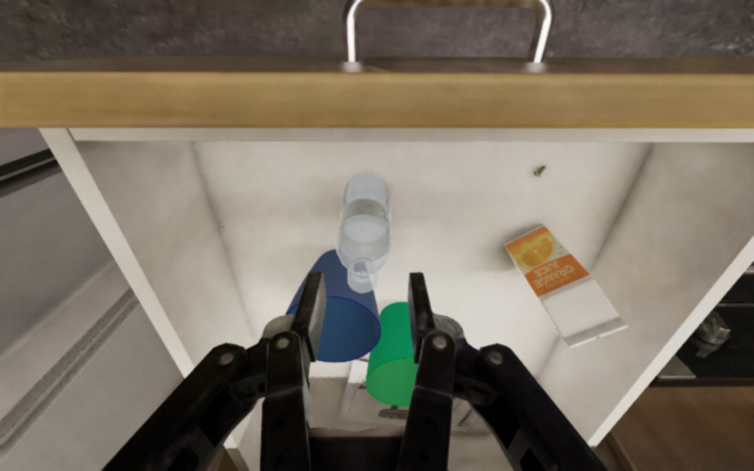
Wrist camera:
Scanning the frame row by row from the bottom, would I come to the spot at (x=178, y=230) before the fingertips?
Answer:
no
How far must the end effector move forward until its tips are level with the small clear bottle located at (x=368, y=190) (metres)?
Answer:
0.085 metres
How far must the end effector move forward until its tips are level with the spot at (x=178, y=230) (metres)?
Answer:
0.071 metres
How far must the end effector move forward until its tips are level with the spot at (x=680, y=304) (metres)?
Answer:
0.039 metres
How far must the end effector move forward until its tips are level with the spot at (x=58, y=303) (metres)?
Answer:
0.068 metres
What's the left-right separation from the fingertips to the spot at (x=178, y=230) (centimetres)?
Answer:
left by 14.0 centimetres
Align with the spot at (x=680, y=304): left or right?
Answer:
right
